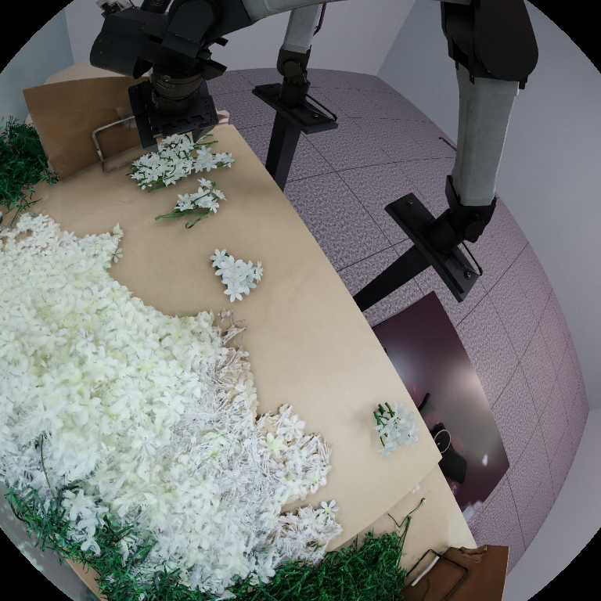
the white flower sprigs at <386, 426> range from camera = 26.7 cm.
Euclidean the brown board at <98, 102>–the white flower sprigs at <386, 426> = 63.3 cm.
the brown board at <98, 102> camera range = 23.7 cm.
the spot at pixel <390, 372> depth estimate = 34.4 cm.
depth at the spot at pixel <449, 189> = 32.8 cm.
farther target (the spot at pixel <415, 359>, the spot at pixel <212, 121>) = The spot at pixel <415, 359>.
